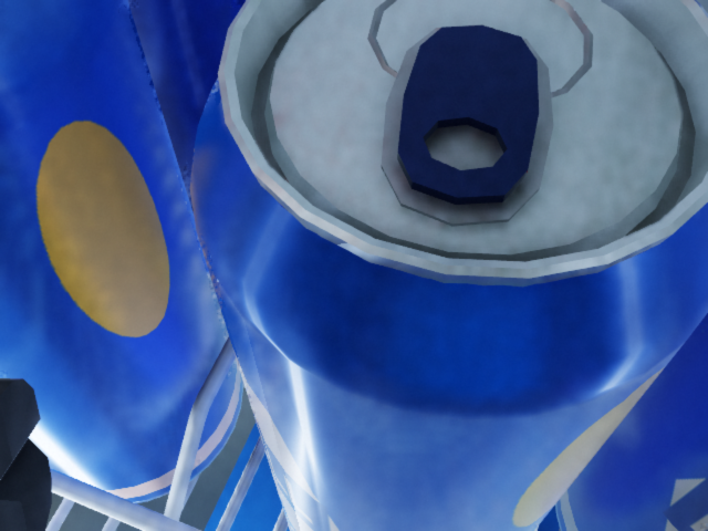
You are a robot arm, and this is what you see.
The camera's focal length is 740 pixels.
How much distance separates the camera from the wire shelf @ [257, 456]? About 8.9 inches
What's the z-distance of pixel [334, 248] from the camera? About 2.7 inches
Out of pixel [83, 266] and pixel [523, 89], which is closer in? Pixel [523, 89]
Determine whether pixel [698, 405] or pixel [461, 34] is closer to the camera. Pixel [461, 34]
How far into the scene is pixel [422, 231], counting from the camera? About 2.8 inches
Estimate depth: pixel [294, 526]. About 6.5 inches
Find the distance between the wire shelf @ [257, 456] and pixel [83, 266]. About 4.7 inches
